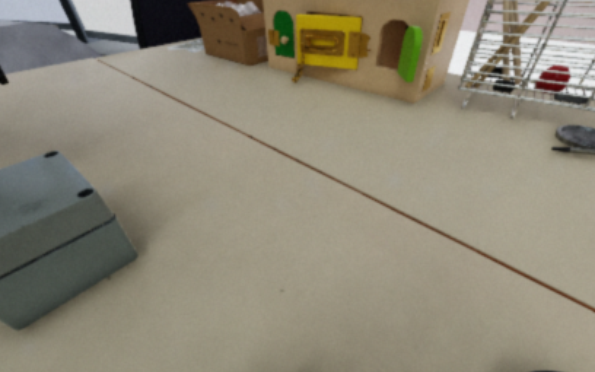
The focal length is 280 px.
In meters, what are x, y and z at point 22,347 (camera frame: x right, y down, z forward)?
(-0.152, 0.091, 0.152)

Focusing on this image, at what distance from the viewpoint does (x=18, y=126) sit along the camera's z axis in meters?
0.388

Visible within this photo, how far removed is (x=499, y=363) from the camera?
135 mm

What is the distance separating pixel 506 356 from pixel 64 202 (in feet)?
0.828

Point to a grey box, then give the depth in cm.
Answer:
[5, 298], 14.7 cm

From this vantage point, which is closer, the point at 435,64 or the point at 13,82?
the point at 435,64

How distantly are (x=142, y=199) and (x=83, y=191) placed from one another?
8.9 cm

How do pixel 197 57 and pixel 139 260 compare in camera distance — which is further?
pixel 197 57

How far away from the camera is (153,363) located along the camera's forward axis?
5.60 inches

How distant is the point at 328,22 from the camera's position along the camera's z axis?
0.422m

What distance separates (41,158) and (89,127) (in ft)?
0.697

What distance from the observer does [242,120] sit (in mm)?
380

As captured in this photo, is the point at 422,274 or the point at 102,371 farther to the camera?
the point at 422,274

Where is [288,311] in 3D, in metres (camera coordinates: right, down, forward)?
(-0.005, 0.076, 0.162)

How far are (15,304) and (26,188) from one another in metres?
0.065

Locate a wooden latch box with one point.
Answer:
[314, 25]

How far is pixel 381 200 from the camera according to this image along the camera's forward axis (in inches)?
9.45

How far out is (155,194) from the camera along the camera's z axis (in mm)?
258

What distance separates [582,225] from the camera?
208 mm
